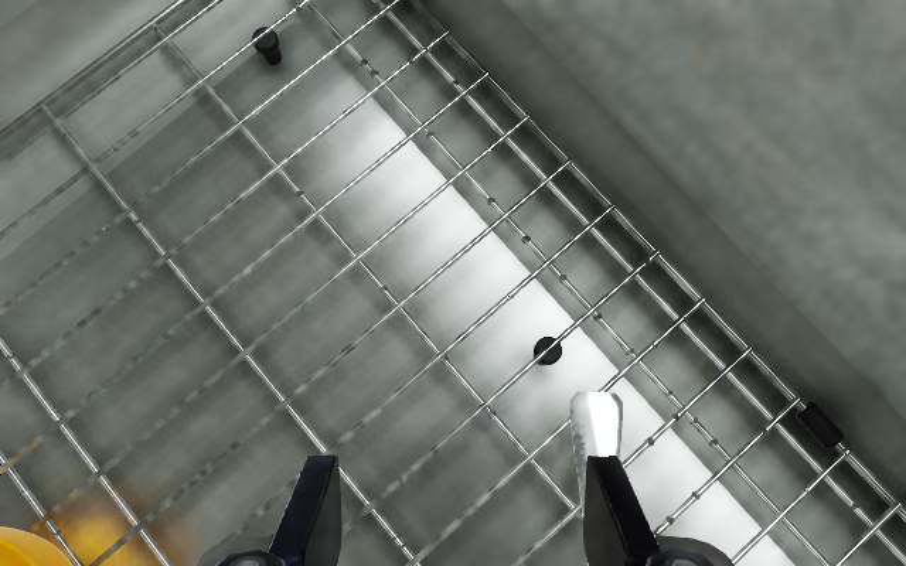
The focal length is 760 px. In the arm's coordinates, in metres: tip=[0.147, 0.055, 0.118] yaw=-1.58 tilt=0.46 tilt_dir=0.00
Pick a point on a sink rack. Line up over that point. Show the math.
Sink rack: at (816, 426)
Where the gripper would land: (459, 465)
Gap right in the picture: about 0.143 m
Gap up in the picture: about 0.015 m
Picture right, in the arm's axes = (cos(yaw), sin(yaw)) = (cos(-1.58), sin(-1.58)) = (-0.009, -1.000)
Picture up, in the arm's axes = (-sin(yaw), cos(yaw)) = (1.000, -0.009)
Move = gap right * picture right + gap up * picture up = 0.143 * (-0.009, -1.000) + 0.015 * (1.000, -0.009) = (0.014, -0.143) m
Target = tip + move = (0.147, 0.055) + (0.014, -0.143) = (0.161, -0.088) m
Length of the move = sqrt(0.014^2 + (-0.143)^2) = 0.144 m
Already lined up (within 0.02 m)? 0.144 >= 0.02, so no
